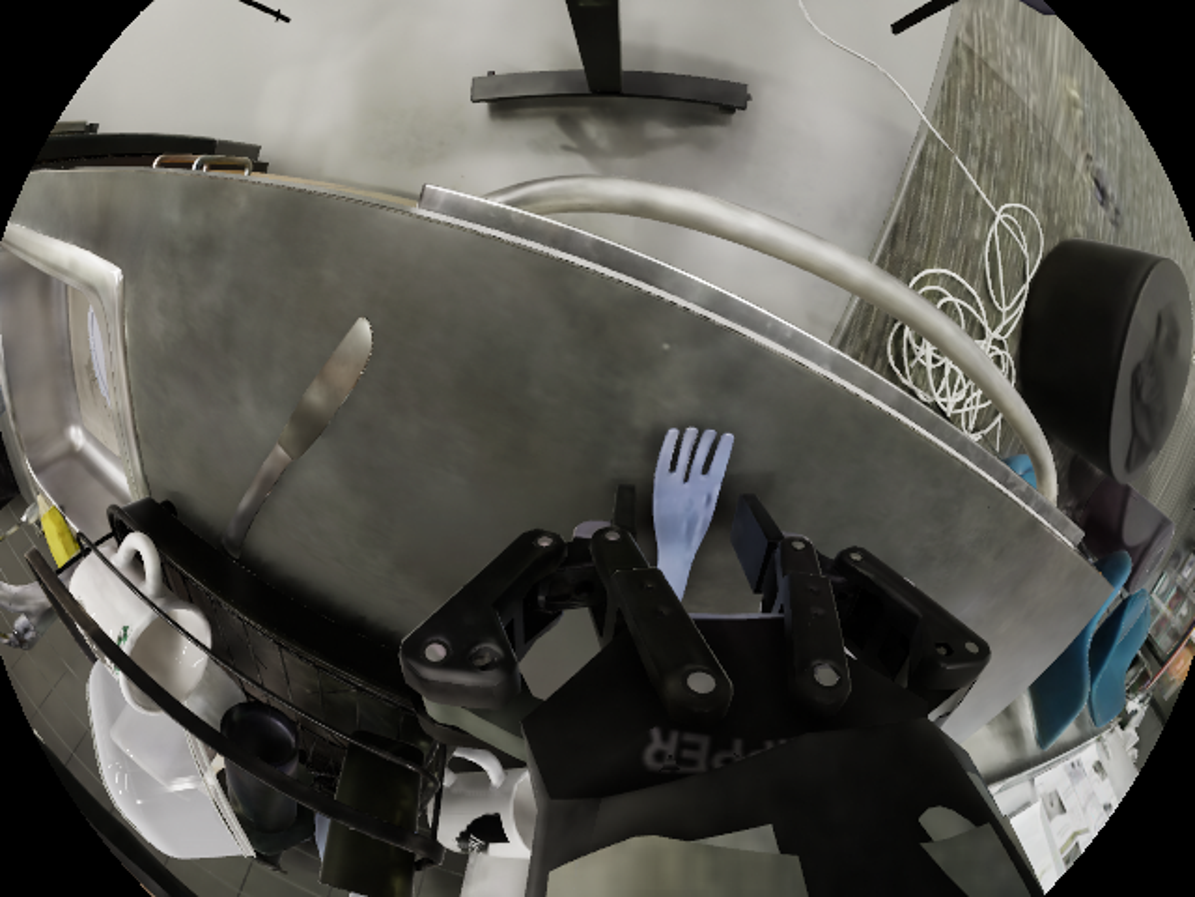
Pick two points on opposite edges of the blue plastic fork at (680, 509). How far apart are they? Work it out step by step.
Physical size ~ 2.5 cm
Edge pixels: (653, 502), (711, 519)
Size in the image = sqrt((711 - 653)**2 + (519 - 502)**2) = 60 px
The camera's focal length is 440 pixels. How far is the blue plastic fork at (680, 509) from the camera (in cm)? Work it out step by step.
Distance = focal length * physical size / size in the image = 440 * 2.5 / 60 = 18.3 cm
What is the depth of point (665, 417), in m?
0.159
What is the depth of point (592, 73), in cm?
59.7
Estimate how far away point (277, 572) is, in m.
0.220
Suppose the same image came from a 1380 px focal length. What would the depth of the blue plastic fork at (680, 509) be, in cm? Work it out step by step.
Distance = focal length * physical size / size in the image = 1380 * 2.5 / 60 = 57.5 cm
